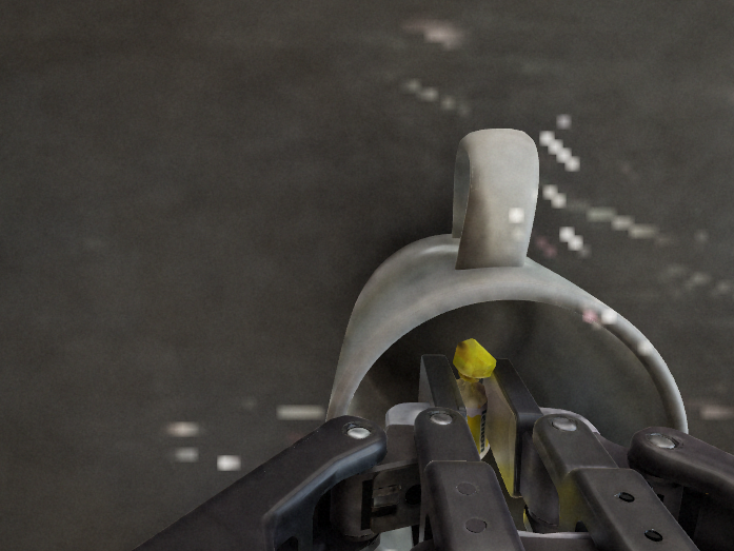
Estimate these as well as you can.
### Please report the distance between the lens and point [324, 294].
0.242 meters

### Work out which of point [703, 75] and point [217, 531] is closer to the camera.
point [217, 531]

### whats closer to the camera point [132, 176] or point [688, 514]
point [688, 514]

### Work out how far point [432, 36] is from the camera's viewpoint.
0.213 meters

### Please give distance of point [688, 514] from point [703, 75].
0.169 meters

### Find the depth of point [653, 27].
0.210 meters

